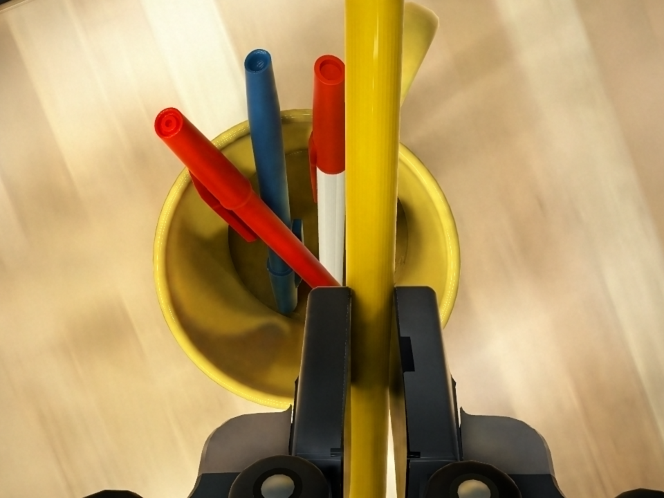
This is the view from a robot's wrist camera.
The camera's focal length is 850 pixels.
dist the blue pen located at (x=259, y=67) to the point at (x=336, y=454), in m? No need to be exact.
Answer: 0.12 m
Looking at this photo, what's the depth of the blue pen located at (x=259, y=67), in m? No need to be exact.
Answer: 0.21 m
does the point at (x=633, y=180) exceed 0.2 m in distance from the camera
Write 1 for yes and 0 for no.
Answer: 1
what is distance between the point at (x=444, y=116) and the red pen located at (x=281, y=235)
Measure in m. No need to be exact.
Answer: 0.11 m
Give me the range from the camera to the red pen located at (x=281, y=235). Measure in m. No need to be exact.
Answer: 0.26 m
